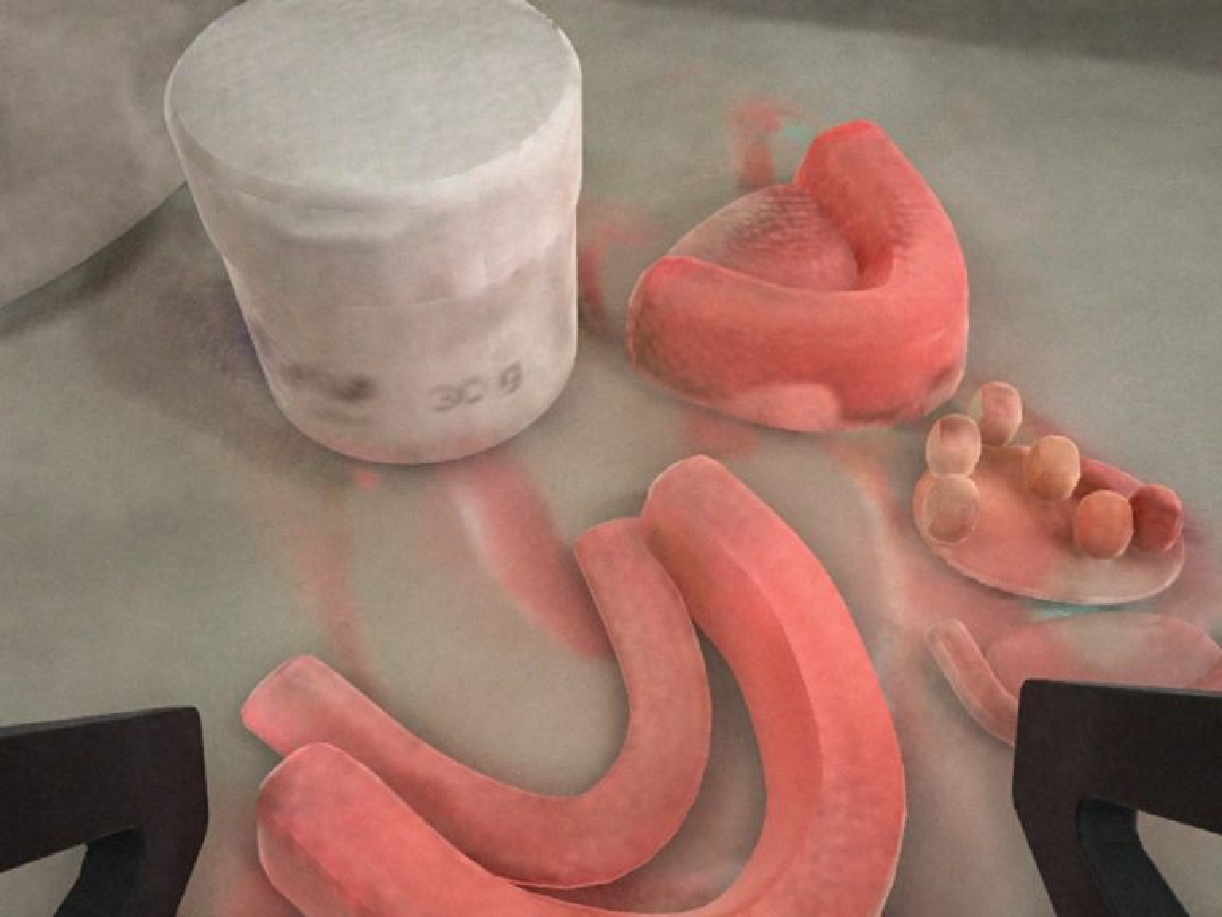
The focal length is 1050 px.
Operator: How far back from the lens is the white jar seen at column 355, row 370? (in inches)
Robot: 5.3 in
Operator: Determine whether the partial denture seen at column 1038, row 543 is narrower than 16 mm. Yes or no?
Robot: no
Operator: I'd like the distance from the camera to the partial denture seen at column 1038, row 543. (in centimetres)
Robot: 13.9 cm
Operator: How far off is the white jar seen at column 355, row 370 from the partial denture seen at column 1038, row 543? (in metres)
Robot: 0.092 m
